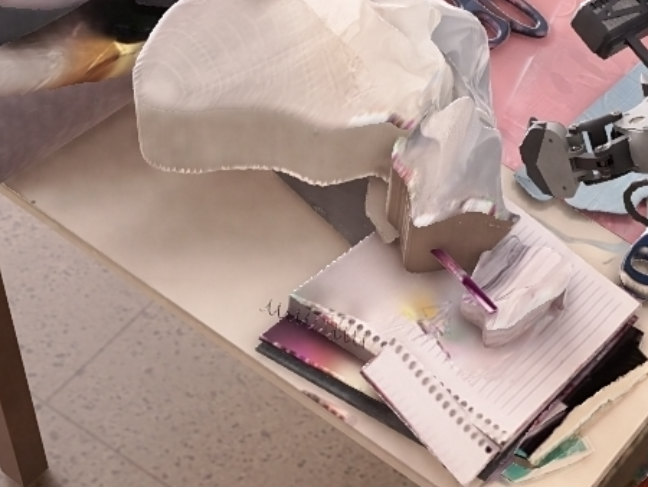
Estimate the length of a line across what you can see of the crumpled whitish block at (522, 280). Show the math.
Actual size ≈ 10.0 cm
Edge pixels: (467, 319), (561, 254)
Size in the image = √((561 - 467)² + (319 - 254)²) = 114 px
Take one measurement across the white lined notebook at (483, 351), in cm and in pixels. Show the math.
Actual size ≈ 22.9 cm
Edge pixels: (349, 250), (561, 410)
Size in the image = √((561 - 349)² + (410 - 250)²) = 266 px
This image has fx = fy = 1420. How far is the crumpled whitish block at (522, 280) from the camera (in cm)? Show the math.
Distance = focal length · actual size / size in the image = 1420 · 10.0 / 114 = 124.6 cm
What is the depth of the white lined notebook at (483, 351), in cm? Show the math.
Distance = focal length · actual size / size in the image = 1420 · 22.9 / 266 = 122.2 cm
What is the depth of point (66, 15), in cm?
114.9
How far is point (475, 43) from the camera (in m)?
1.282
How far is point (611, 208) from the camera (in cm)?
133.6
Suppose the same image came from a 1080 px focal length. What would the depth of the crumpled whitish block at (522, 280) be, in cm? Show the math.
Distance = focal length · actual size / size in the image = 1080 · 10.0 / 114 = 94.7 cm
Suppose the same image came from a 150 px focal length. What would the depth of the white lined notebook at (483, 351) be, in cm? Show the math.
Distance = focal length · actual size / size in the image = 150 · 22.9 / 266 = 12.9 cm
